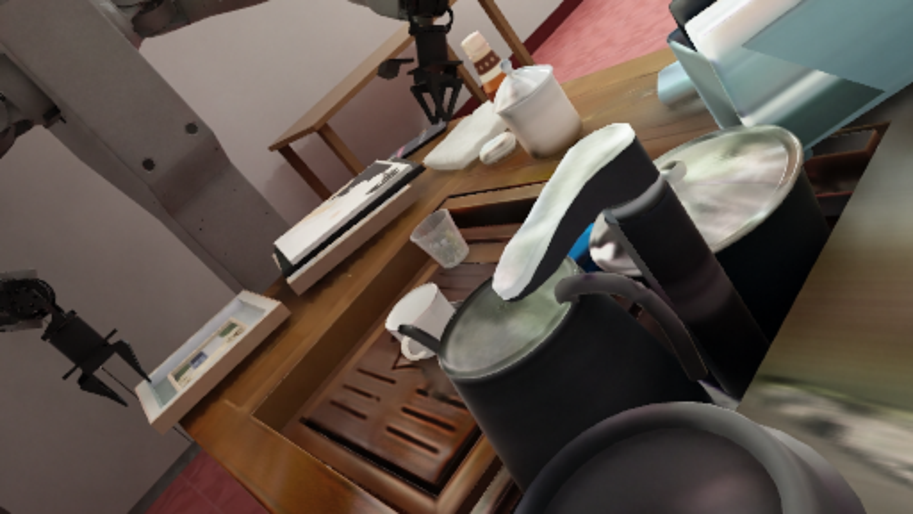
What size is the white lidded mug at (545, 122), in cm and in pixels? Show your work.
Physical size ≈ 8.8 cm
Edge pixels: (527, 97), (566, 149)
Size in pixels = √((566 − 527)² + (149 − 97)²) = 65 px
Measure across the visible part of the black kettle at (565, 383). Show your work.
Physical size ≈ 14.0 cm
Edge pixels: (485, 434), (675, 315)
Size in pixels = √((675 − 485)² + (434 − 315)²) = 224 px
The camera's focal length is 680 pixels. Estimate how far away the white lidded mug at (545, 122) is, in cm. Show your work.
Depth = focal length × physical size / size in pixels = 680 × 8.8 / 65 = 92.1 cm
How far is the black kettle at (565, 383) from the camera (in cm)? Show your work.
Depth = focal length × physical size / size in pixels = 680 × 14.0 / 224 = 42.5 cm
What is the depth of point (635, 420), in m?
0.186
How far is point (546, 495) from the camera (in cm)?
19.0
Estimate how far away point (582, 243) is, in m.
0.720
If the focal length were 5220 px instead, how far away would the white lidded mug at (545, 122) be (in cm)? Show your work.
Depth = focal length × physical size / size in pixels = 5220 × 8.8 / 65 = 706.7 cm
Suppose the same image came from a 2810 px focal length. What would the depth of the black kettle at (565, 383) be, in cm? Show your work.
Depth = focal length × physical size / size in pixels = 2810 × 14.0 / 224 = 175.6 cm
